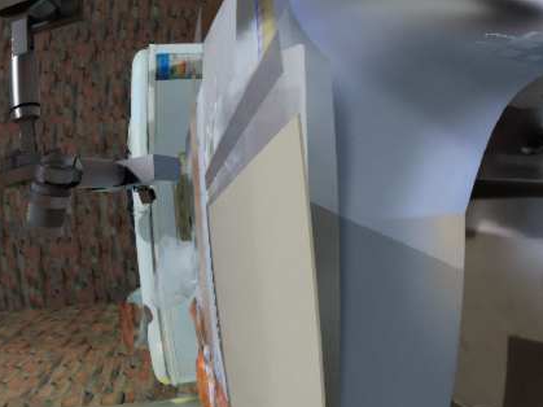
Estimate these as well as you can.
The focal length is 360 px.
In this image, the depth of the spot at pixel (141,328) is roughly 98.2 centimeters.
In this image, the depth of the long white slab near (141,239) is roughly 97.6 centimeters.
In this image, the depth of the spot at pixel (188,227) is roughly 76.9 centimeters.
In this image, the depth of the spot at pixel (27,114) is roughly 65.4 centimeters.
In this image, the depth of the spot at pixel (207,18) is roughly 170.2 centimeters.
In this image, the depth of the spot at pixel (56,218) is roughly 45.4 centimeters.
